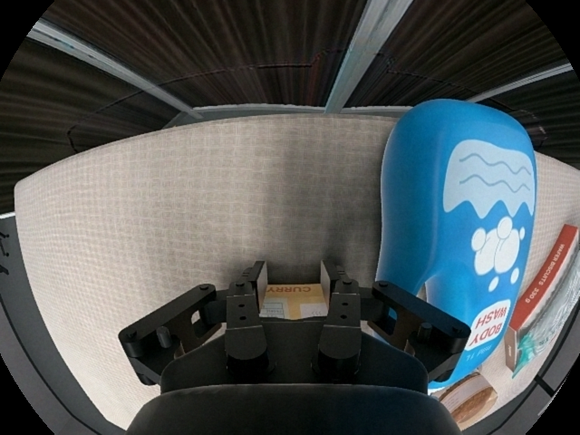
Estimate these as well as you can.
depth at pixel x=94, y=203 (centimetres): 15
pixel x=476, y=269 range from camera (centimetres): 9
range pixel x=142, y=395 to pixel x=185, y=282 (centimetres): 26
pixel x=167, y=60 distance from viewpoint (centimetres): 35
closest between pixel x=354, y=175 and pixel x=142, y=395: pixel x=354, y=175
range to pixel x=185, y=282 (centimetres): 16
